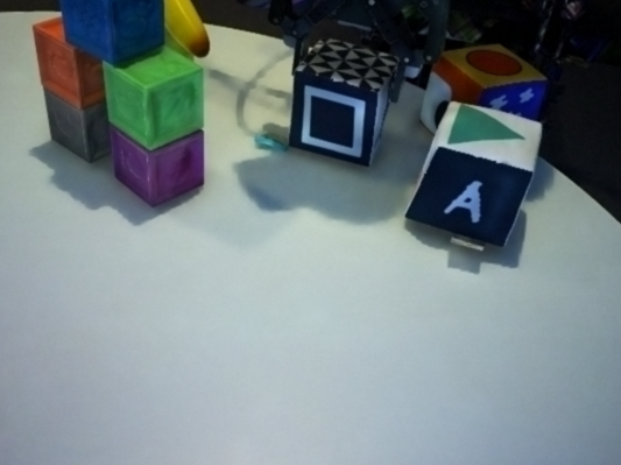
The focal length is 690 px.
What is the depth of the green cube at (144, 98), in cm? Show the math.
Physical size ≈ 7.6 cm
Edges: (107, 103), (203, 92)
Size in the image = sqrt((203 - 107)^2 + (103 - 92)^2) = 97 px
Distance from the camera = focal length * physical size / size in the image = 690 * 7.6 / 97 = 54.1 cm
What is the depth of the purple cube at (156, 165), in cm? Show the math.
Physical size ≈ 7.5 cm
Edges: (113, 165), (203, 165)
Size in the image = 203 - 113 = 90 px
Distance from the camera = focal length * physical size / size in the image = 690 * 7.5 / 90 = 57.5 cm
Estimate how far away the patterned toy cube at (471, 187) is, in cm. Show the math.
Physical size ≈ 11.2 cm
Edges: (450, 240), (501, 112)
Size in the image = sqrt((501 - 450)^2 + (240 - 112)^2) = 138 px
Distance from the camera = focal length * physical size / size in the image = 690 * 11.2 / 138 = 56.0 cm
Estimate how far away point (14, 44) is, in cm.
74.5
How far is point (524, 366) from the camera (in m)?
0.47
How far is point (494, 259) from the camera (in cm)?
54.7
